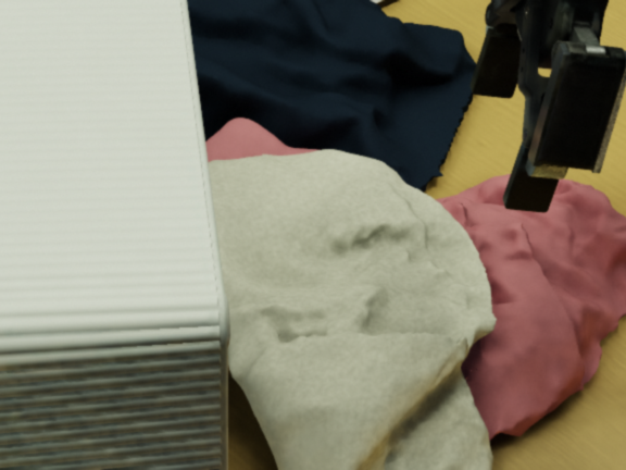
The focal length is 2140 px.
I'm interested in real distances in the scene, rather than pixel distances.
dist point (134, 49) to point (243, 3) ... 409 mm
dist point (349, 385) to point (370, 266) ... 102 mm
dist point (189, 150) to point (112, 400) ... 117 mm
distance camera to point (243, 3) ... 1339 mm
measured depth of point (370, 266) ... 1157 mm
point (601, 421) range from camera ... 1147 mm
distant one of point (189, 150), point (349, 385) ... Point (349, 385)
